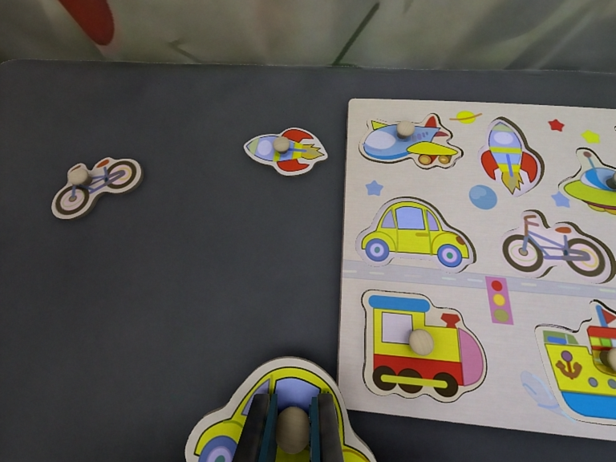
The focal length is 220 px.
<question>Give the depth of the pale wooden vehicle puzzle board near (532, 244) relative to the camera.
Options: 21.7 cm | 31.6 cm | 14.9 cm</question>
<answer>14.9 cm</answer>
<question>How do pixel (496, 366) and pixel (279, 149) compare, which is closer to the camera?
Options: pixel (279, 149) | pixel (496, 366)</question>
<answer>pixel (496, 366)</answer>
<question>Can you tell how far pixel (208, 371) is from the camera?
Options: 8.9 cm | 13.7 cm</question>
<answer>13.7 cm</answer>
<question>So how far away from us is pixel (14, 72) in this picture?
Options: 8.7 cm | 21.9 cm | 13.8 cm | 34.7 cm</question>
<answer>21.9 cm</answer>
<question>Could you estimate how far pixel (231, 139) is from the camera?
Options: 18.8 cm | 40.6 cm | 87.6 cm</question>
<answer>18.8 cm</answer>
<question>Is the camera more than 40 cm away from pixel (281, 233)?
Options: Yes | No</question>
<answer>No</answer>
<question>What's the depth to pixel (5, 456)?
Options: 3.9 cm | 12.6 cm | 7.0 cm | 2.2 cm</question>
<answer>12.6 cm</answer>
